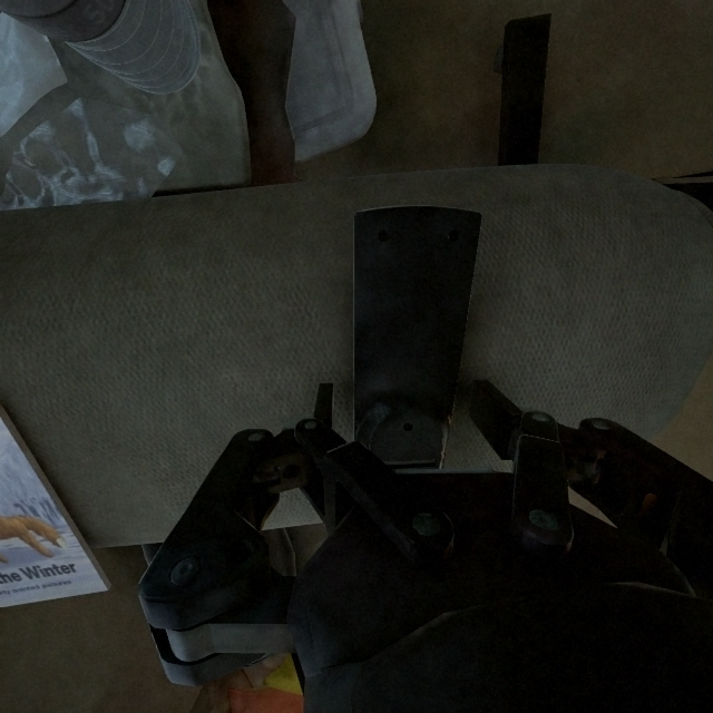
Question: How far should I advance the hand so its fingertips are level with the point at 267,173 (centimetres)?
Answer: roughly 33.4 cm

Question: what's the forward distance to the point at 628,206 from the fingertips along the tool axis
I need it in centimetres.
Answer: roughly 3.0 cm

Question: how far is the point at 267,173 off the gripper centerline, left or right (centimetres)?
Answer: left by 12.1 cm

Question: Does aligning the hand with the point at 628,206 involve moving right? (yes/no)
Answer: yes

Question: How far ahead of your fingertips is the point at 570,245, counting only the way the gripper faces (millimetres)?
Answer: roughly 14 mm

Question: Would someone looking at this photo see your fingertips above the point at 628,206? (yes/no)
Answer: no

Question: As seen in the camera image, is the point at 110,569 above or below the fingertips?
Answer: below

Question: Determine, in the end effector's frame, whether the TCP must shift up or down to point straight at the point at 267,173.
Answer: up

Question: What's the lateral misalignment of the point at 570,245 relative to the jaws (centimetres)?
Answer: right by 8.6 cm

